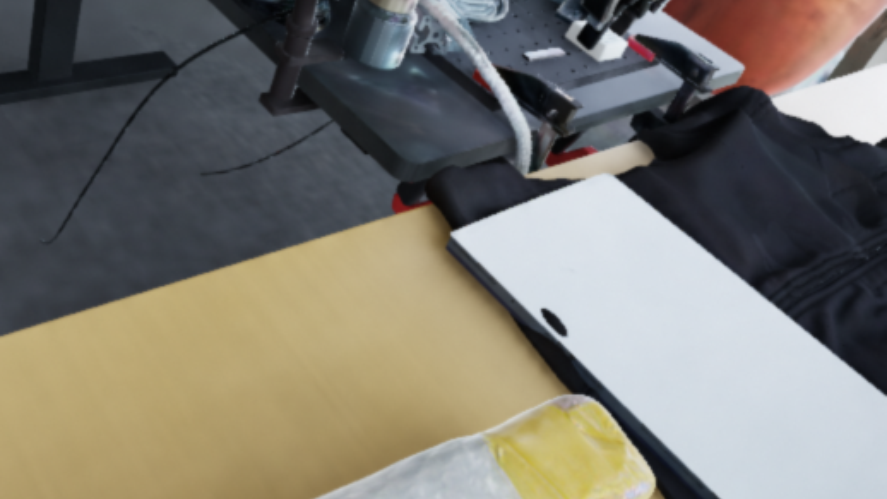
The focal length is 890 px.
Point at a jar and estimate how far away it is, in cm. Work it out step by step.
Location: (384, 48)
Opposite edges: (347, 22), (407, 44)
Span in pixels = √((407 − 347)² + (44 − 22)²) = 64 px
Physical span ≈ 5.7 cm
Distance = focal length × physical span ÷ span in pixels = 890 × 5.7 ÷ 64 = 79.3 cm
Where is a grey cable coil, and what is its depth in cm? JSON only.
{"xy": [487, 7], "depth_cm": 91.8}
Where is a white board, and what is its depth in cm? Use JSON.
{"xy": [627, 271], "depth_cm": 64.0}
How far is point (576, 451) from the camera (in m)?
0.409
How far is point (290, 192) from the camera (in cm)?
185.1
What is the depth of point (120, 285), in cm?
151.4
